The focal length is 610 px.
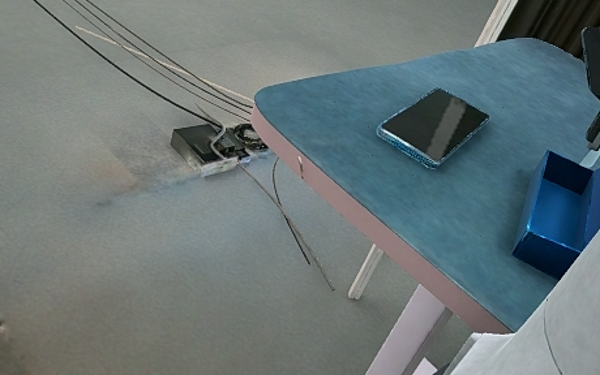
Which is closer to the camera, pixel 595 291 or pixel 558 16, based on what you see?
pixel 595 291

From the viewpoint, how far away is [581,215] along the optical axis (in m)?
0.587

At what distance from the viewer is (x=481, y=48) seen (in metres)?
0.926

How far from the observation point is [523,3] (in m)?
1.047

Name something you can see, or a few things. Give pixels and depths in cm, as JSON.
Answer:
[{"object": "black smartphone", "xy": [450, 117], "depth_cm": 67.7}]

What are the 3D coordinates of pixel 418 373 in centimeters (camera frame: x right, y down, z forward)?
(25.3, 39.7, 132.3)

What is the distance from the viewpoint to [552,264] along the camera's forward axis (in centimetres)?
50.9

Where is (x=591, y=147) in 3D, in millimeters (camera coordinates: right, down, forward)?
(258, -35, 539)

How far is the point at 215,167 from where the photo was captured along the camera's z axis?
167.7 centimetres

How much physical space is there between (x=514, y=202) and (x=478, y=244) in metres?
0.098

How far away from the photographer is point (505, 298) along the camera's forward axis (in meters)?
0.476

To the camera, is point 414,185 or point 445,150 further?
point 445,150

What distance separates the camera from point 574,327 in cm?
21.9

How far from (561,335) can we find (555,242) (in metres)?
0.296

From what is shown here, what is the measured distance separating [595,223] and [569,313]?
337 mm

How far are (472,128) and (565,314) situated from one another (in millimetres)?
469

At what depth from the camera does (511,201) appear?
23.42 inches

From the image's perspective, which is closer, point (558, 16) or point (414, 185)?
point (414, 185)
